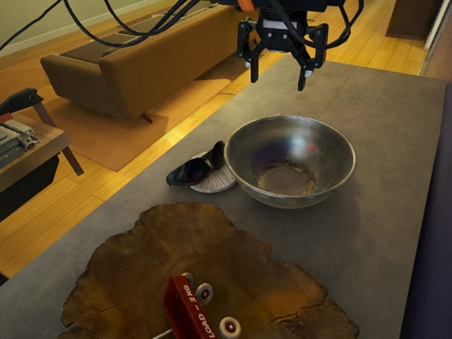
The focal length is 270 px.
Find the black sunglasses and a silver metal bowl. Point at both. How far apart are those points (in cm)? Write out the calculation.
Black sunglasses: pixel (189, 174), depth ≈ 45.8 cm
Silver metal bowl: pixel (280, 163), depth ≈ 50.0 cm
Gap in the image plane ≈ 16.1 cm
Depth gap = 50.0 - 45.8 = 4.2 cm
Total distance = √(gap in the image plane² + depth gap²) = √(16.1² + 4.2²) = 16.6 cm
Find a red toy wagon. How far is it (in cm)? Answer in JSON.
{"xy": [176, 306], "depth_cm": 31.0}
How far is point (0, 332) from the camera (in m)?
0.322
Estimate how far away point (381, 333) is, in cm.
29.6
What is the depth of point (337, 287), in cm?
33.5
